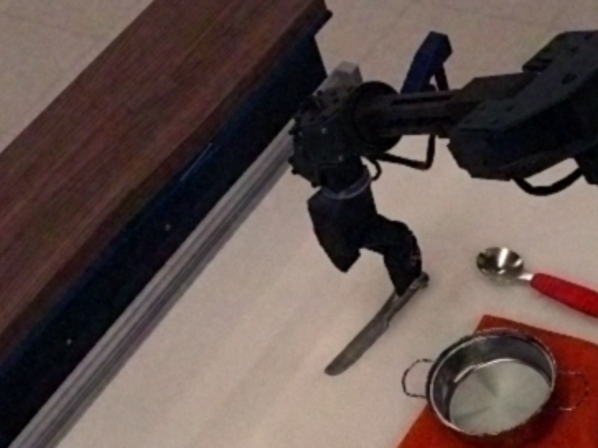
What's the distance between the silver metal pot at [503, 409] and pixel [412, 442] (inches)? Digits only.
2.9
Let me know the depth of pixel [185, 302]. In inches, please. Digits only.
47.1
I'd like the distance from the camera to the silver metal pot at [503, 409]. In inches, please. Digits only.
39.7
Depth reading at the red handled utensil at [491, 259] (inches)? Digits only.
44.3
